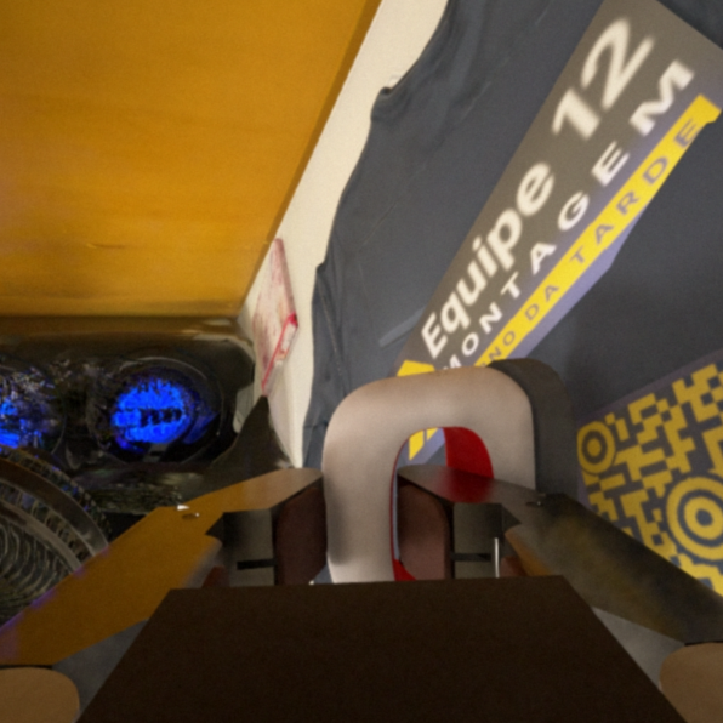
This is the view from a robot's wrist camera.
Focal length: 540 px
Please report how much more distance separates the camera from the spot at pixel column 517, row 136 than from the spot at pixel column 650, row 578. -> Around 6.7 inches, I think.
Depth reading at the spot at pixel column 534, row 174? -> The spot at pixel column 534, row 174 sits about 10.2 inches away.
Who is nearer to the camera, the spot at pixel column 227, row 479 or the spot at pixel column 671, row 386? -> The spot at pixel column 671, row 386 is the nearer one.
